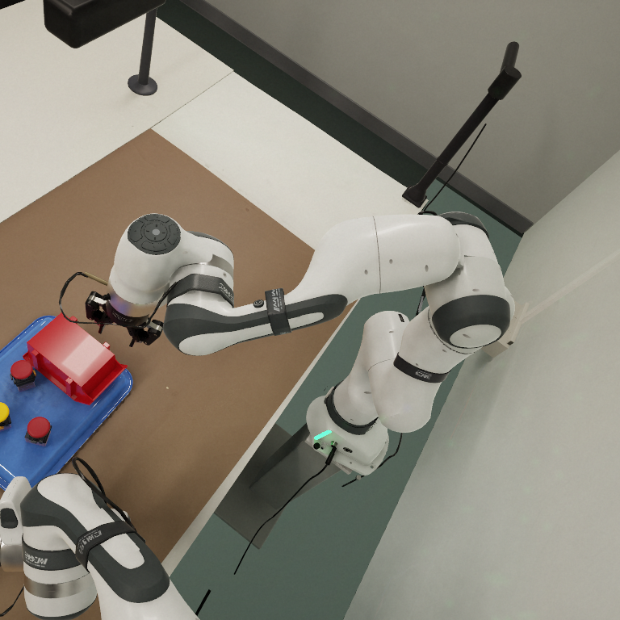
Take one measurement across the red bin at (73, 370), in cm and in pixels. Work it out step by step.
Actual size ≈ 17.3 cm
Edges: (40, 330), (108, 386)
Apparent size = √((108 - 40)² + (386 - 330)²) = 88 px
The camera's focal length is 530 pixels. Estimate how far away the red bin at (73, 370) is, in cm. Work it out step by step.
Distance from the camera = focal length × actual size / apparent size = 530 × 17.3 / 88 = 104.2 cm
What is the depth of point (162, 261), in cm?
72.3
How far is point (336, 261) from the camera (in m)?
0.719
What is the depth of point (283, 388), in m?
1.251
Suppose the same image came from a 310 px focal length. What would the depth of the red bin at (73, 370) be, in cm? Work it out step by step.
Distance from the camera = focal length × actual size / apparent size = 310 × 17.3 / 88 = 60.9 cm
